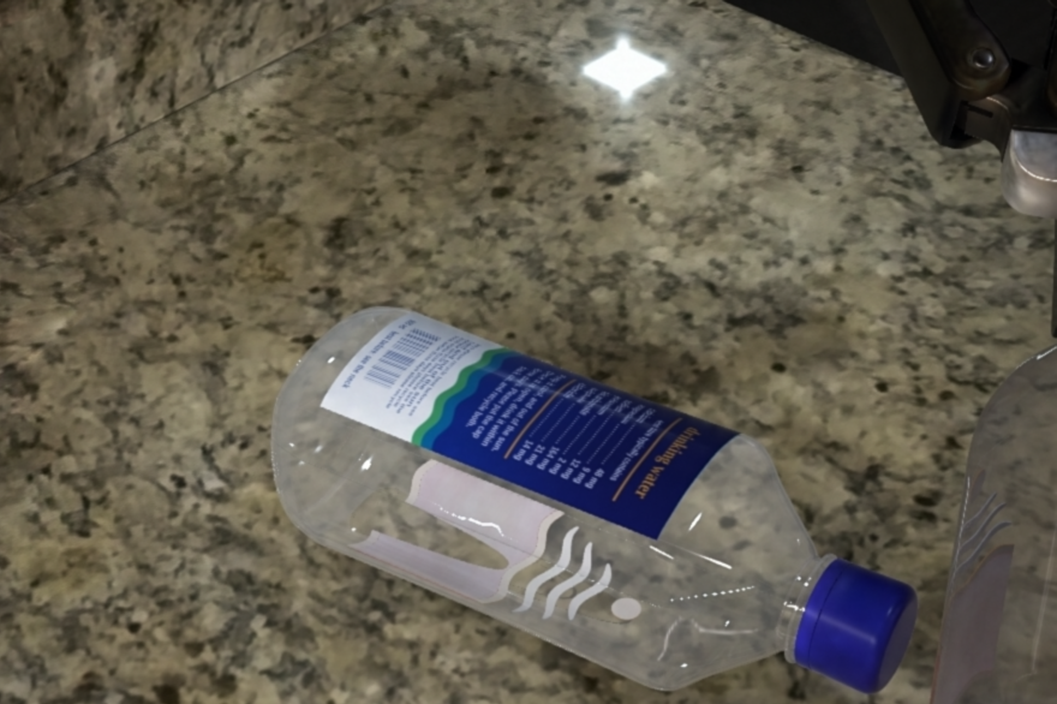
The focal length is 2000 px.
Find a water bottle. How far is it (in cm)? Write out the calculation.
Pixel: (688, 556)
Edge pixels: (500, 620), (594, 380)
Apparent span = √((594 − 500)² + (620 − 380)²) = 258 px
Actual span ≈ 7.0 cm
Depth = focal length × actual span / apparent span = 2000 × 7.0 / 258 = 54.3 cm
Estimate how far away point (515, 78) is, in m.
0.792
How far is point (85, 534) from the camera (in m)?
0.602
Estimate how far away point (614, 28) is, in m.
0.819
